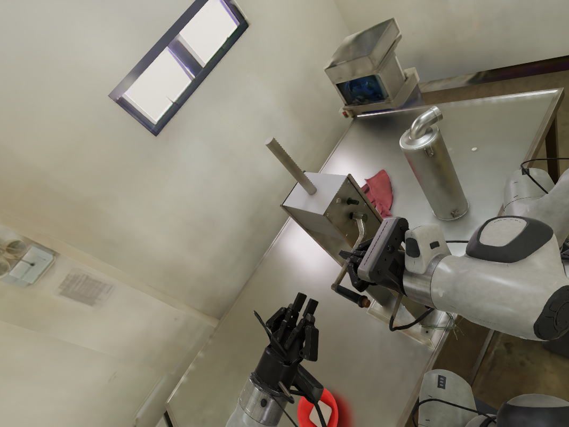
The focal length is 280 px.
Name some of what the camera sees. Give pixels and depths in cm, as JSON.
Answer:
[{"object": "piston rod", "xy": [288, 160], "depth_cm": 65.8}, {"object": "steel cylinder", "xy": [444, 179], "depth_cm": 113.4}, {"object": "crank handle", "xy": [359, 298], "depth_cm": 57.7}, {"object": "grey machine", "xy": [361, 53], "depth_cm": 180.7}]

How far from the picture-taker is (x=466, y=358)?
1644mm

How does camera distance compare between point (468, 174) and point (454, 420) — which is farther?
point (468, 174)

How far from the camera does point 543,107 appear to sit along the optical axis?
136.7 cm

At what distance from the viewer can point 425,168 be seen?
3.607ft

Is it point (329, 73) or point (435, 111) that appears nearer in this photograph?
point (435, 111)

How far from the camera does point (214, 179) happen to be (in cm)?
239.3

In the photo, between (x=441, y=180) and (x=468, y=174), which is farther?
(x=468, y=174)

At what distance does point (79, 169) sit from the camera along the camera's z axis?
1.780 metres

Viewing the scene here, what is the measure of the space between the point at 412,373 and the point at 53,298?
1942 millimetres

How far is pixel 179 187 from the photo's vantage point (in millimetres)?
2219

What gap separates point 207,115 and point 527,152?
6.560 ft

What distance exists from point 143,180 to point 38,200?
64.7cm

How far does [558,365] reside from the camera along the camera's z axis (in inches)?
56.82

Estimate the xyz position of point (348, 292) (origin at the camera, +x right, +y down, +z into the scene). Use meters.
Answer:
(0.132, 0.165, 0.603)

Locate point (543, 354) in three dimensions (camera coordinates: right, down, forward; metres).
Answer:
(1.265, 0.694, 1.492)

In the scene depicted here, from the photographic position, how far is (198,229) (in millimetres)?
2387

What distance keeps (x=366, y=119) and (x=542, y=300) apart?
1966mm
